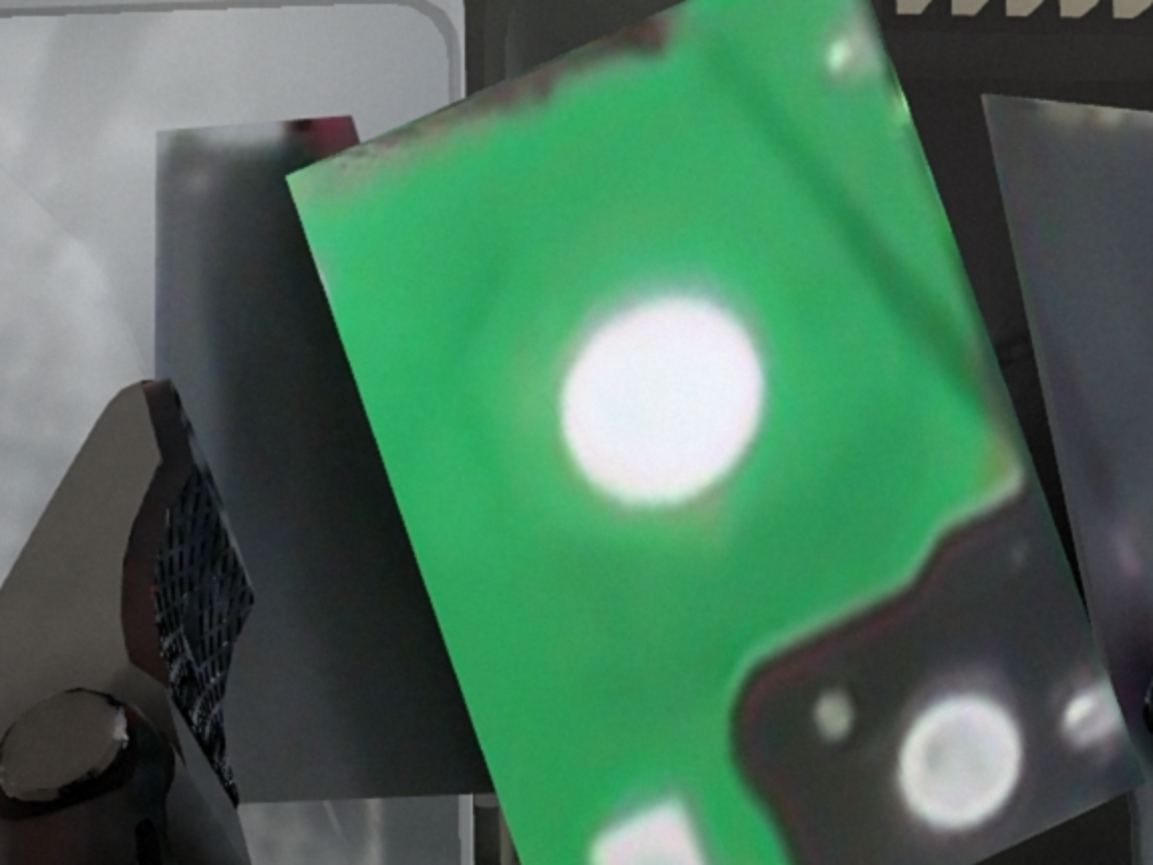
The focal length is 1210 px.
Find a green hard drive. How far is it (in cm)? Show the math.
Pixel: (606, 387)
Edges: (422, 575), (1000, 372)
Size in pixels = sqrt((1000 - 422)^2 + (575 - 372)^2) = 613 px
Real size: about 6.8 cm
Depth = focal length * real size / size in pixels = 1210 * 6.8 / 613 = 13.4 cm
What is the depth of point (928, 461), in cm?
13.6
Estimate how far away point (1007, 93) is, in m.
0.191
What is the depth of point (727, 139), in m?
0.137
